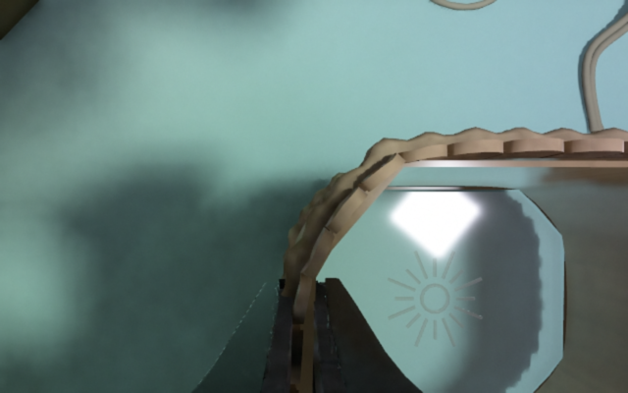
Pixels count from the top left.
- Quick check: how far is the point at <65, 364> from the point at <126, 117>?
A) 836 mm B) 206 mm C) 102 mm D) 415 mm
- C) 102 mm
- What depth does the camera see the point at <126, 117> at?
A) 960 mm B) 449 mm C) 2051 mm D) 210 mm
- D) 210 mm
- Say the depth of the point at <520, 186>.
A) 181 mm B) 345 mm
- A) 181 mm
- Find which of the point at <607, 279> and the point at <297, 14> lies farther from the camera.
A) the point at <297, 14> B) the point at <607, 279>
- A) the point at <297, 14>
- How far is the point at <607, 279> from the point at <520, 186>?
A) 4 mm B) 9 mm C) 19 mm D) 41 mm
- D) 41 mm
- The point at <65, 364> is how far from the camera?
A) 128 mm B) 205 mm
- B) 205 mm
